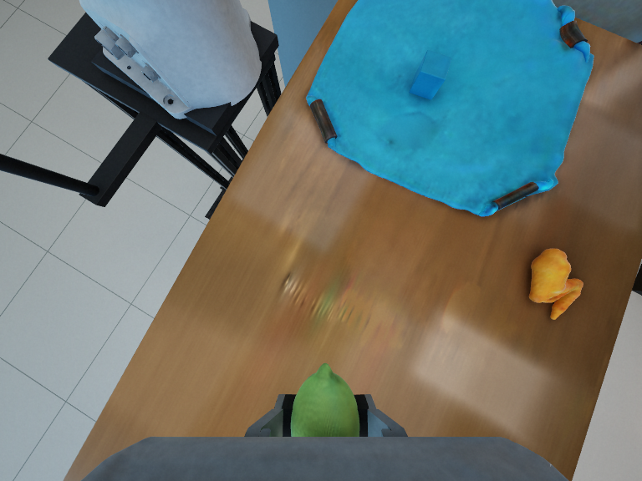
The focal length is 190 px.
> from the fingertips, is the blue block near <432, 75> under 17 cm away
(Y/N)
N
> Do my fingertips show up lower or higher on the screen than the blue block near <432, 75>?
lower
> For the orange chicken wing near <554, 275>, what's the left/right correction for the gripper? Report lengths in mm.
233 mm right
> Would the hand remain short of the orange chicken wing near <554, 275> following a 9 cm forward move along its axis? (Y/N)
N
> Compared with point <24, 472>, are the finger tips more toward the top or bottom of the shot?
top
